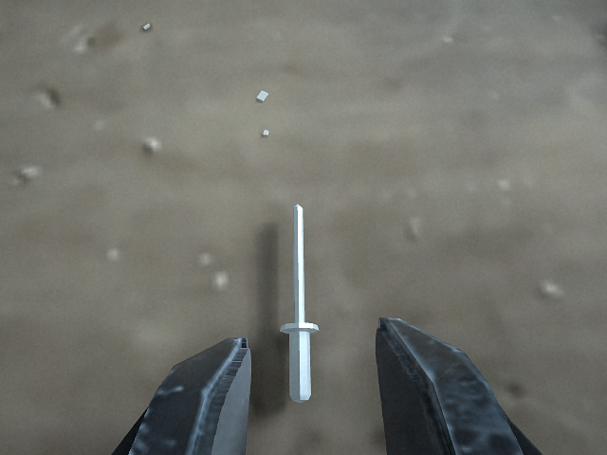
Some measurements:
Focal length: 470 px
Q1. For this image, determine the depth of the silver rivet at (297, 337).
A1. 3.6 in

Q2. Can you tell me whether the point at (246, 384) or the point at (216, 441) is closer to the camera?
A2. the point at (216, 441)

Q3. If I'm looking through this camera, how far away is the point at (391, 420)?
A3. 2.6 in

